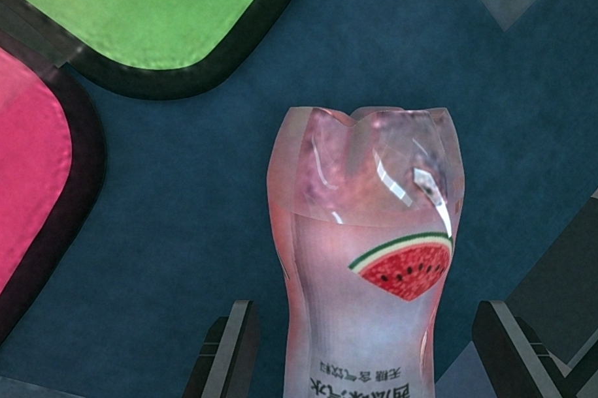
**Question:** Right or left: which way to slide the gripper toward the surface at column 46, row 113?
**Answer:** left

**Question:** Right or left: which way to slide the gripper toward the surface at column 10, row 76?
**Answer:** left

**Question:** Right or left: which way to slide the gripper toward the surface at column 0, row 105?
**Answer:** left

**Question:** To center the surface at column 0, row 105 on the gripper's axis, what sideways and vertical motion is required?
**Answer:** left by 12.2 cm, up by 7.5 cm

